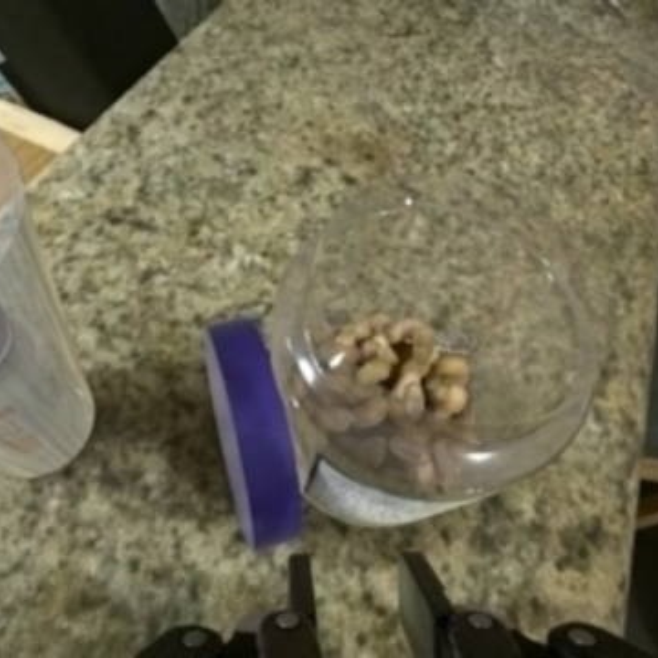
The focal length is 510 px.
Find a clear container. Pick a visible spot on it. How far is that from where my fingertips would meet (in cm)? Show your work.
Where the fingertips would meet: at (354, 586), depth ≈ 15.1 cm
Clear container: at (421, 282), depth ≈ 28.1 cm
Ahead = object depth − fingertip depth = 28.1 − 15.1 = 13.0 cm
Right of the fingertips ≈ 5.4 cm
Down from the fingertips ≈ -10.3 cm
Total distance = √(ahead² + right² + down²) = √(13.0² + 5.4² + (-10.3)²) = 17.4 cm
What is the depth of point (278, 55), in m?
0.512
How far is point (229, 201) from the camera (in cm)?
41.0
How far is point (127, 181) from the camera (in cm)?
41.2
